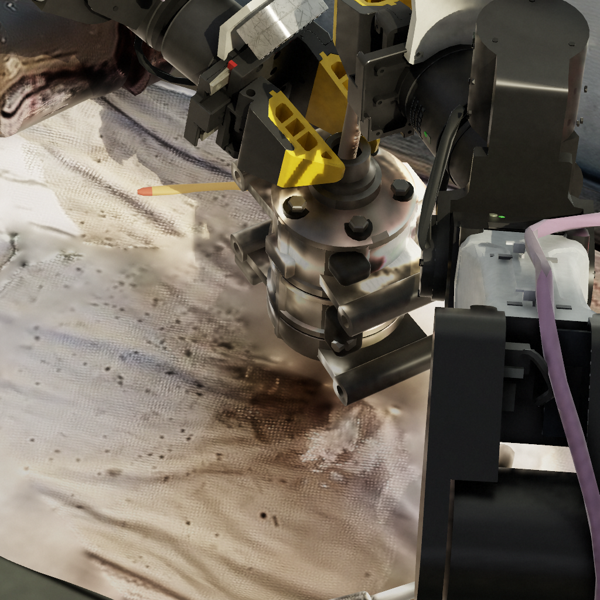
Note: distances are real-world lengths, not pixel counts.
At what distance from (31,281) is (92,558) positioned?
0.25m

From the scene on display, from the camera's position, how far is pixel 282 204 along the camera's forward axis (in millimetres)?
1501

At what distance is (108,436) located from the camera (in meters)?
1.53

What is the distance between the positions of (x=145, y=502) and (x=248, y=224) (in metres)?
0.26

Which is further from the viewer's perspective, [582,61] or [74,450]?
[74,450]

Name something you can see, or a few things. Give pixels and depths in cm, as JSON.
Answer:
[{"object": "small paint brush", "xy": [204, 187], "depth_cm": 169.8}]

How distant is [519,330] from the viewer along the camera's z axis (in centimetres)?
100.1

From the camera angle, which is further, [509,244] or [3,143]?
[3,143]

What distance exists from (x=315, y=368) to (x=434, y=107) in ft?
1.13

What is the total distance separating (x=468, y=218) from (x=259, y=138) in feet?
0.97

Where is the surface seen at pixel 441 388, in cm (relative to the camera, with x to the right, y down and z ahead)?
(5.7, 3.6, 97.2)

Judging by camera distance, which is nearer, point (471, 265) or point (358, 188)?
point (471, 265)

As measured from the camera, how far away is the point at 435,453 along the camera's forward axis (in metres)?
0.97

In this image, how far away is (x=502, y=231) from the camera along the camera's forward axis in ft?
3.85

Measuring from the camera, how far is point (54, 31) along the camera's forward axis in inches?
66.52

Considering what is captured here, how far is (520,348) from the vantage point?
98.2cm

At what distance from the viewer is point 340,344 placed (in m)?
1.53

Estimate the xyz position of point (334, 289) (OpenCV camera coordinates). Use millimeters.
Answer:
(22, -6, 1503)
